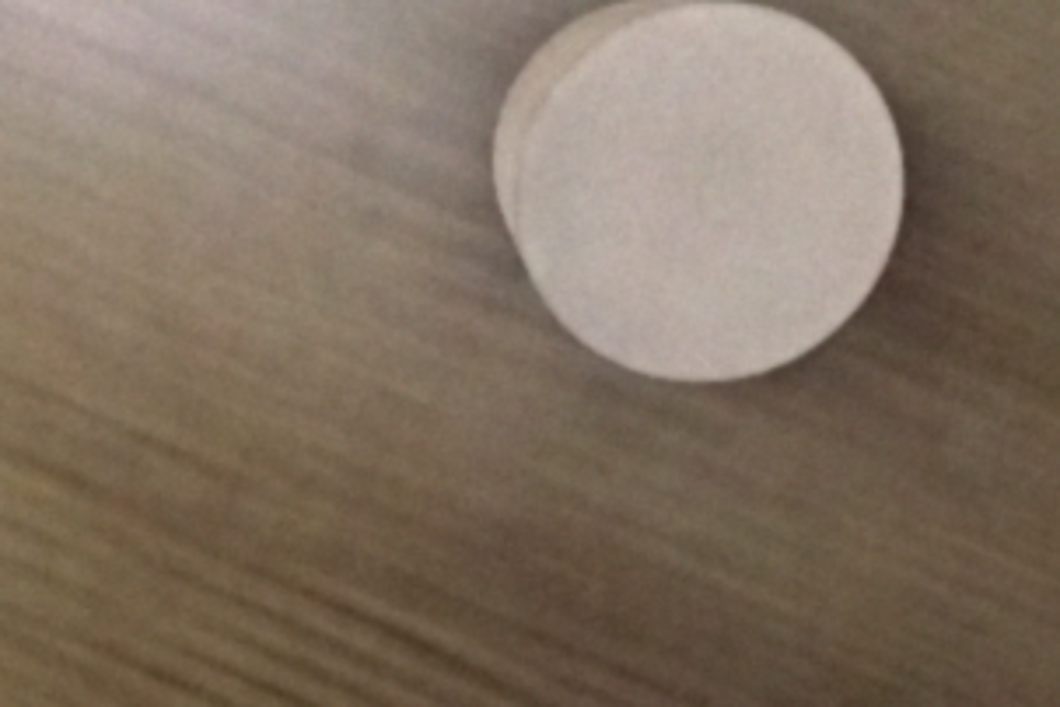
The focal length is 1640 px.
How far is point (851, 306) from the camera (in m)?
0.125
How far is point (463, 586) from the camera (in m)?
0.163
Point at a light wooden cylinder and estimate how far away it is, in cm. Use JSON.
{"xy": [715, 194], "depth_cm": 12.3}
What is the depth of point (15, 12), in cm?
15.1
